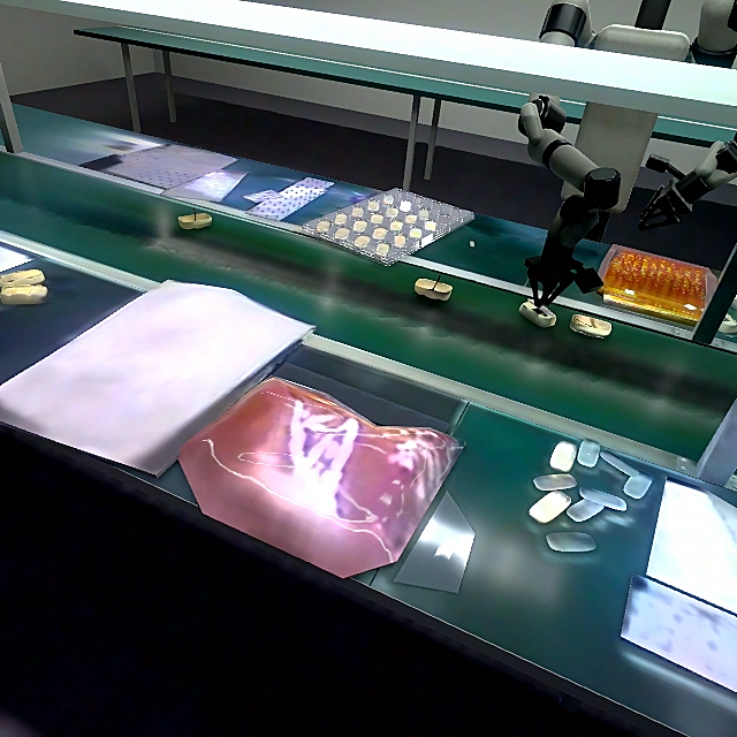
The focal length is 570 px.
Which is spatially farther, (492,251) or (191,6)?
(492,251)

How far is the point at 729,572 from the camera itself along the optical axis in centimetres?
72.3

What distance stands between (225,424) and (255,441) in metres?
0.053

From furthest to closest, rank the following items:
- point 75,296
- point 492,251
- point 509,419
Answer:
1. point 492,251
2. point 75,296
3. point 509,419

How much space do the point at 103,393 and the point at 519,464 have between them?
2.131ft

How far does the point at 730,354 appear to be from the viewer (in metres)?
1.170

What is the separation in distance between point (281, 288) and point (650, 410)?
0.759 m

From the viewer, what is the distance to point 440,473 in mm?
812

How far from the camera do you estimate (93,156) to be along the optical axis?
72.21 inches

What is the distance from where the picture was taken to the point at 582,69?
2.597 ft

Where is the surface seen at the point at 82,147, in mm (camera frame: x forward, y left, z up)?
(1890, 942, 726)

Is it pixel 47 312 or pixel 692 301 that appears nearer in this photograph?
pixel 47 312

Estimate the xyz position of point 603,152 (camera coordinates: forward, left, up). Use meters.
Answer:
(1.440, -0.591, 0.542)

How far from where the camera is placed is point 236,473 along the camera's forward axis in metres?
0.746

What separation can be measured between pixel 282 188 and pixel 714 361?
1.237 metres

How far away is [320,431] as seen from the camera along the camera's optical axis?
0.826 meters

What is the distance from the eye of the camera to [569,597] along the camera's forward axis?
0.680 metres

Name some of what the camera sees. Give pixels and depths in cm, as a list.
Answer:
- clear plastic tray (450, 215): 160.6 cm
- label sheet (650, 621): 65.9 cm
